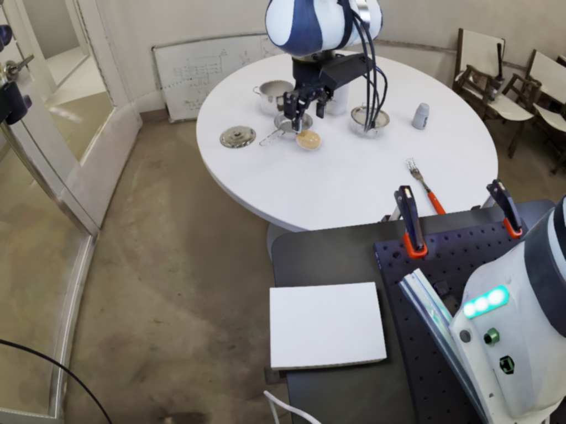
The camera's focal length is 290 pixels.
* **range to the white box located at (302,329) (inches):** 11.7
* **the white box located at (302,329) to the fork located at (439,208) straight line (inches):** 16.7
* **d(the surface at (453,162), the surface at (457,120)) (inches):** 9.1
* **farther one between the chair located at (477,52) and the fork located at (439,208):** chair
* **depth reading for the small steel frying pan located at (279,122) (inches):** 29.4
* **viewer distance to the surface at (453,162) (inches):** 25.9
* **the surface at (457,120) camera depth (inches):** 30.6
